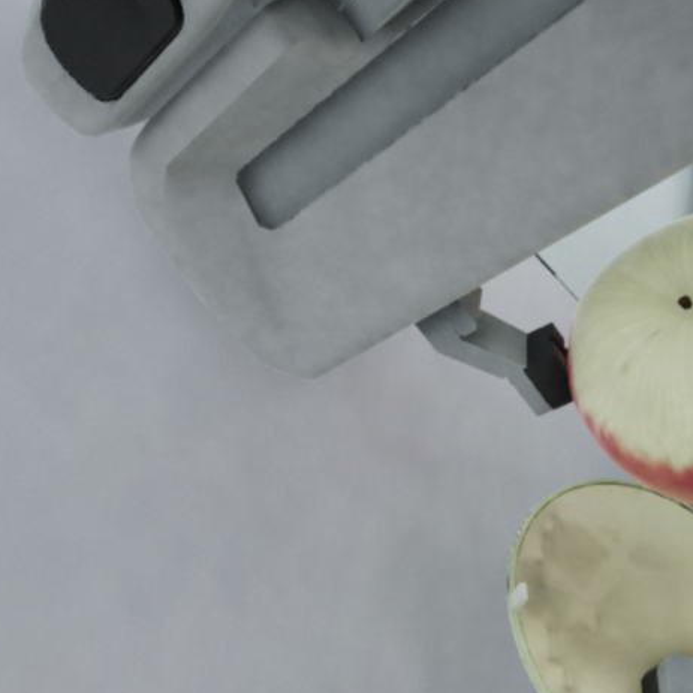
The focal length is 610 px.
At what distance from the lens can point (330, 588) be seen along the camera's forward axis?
22.9 cm

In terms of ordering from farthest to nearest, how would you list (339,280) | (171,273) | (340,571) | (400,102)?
(340,571), (171,273), (339,280), (400,102)

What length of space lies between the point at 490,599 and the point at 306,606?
10.0 centimetres

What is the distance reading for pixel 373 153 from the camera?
0.13 meters

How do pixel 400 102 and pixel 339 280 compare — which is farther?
pixel 339 280

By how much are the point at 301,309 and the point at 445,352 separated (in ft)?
0.13

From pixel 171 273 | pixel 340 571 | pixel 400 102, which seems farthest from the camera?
pixel 340 571

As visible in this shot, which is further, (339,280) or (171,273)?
(171,273)

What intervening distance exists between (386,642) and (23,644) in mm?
127

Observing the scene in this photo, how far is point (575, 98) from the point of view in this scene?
0.11 m

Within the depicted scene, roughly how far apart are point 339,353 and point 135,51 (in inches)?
3.19

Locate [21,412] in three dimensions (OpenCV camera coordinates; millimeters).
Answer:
(-88, 18, 180)

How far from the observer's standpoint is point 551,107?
11.7 cm

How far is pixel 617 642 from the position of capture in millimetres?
171

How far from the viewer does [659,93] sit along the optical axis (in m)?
0.11

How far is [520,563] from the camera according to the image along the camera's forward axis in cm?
18.4

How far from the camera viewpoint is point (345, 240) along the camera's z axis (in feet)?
0.47

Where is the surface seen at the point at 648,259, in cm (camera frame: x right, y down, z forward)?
(7.2, -2.1, 14.0)

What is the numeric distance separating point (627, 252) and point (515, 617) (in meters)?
0.11

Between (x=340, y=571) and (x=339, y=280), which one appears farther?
(x=340, y=571)

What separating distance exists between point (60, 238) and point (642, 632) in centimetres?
20.8

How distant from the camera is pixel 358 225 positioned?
14.1 cm

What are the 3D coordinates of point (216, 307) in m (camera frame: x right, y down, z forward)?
(-0.032, -0.010, 0.160)
